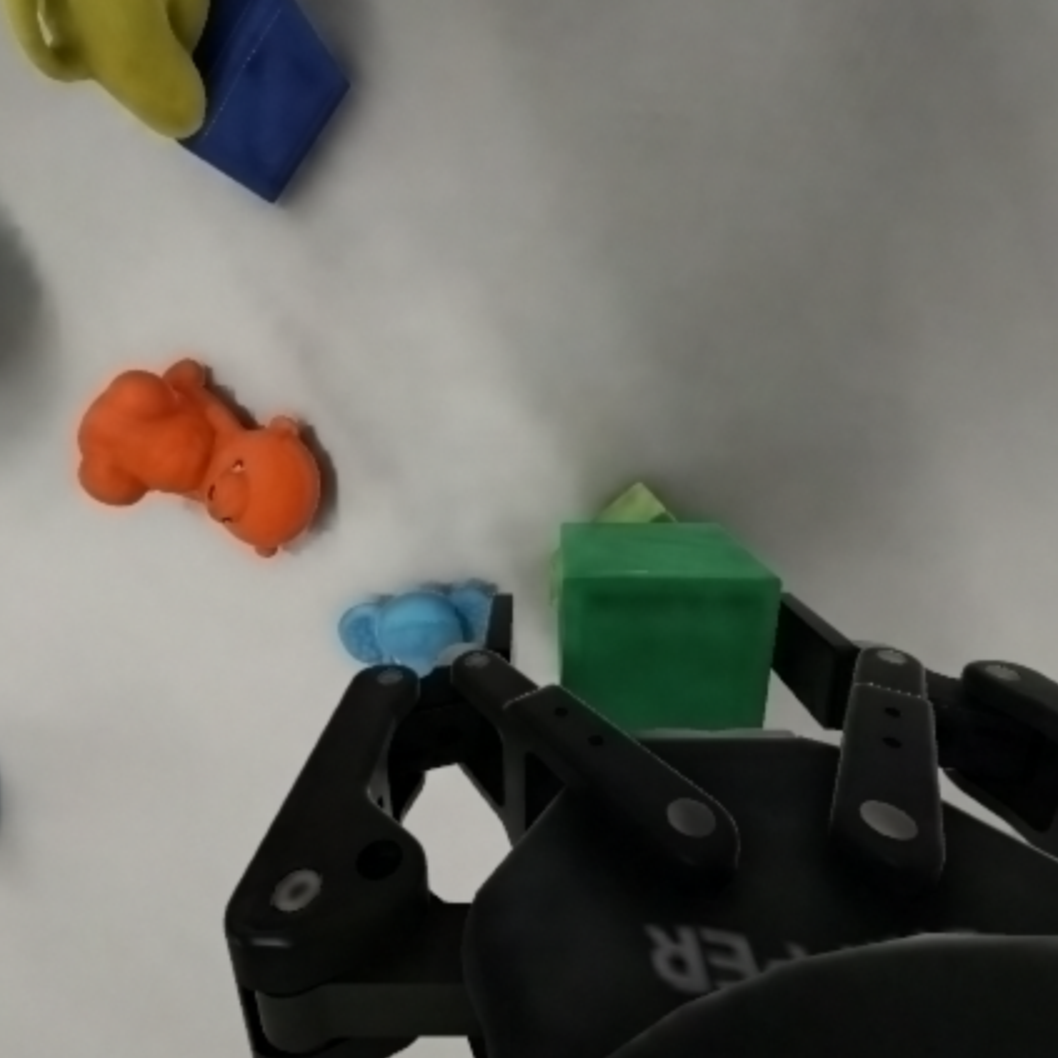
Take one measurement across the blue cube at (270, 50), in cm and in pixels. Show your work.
True span: about 4.4 cm
Edges: (197, 44), (332, 55)
Span in pixels = sqrt((332 - 197)^2 + (55 - 44)^2) = 135 px
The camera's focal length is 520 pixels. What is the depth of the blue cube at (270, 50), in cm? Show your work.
Distance from the camera = focal length * true span / span in pixels = 520 * 4.4 / 135 = 16.9 cm
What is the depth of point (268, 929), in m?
0.06
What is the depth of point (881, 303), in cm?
20.7
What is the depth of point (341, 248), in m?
0.21
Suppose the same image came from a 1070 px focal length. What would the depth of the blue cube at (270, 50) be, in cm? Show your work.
Distance from the camera = focal length * true span / span in pixels = 1070 * 4.4 / 135 = 34.9 cm
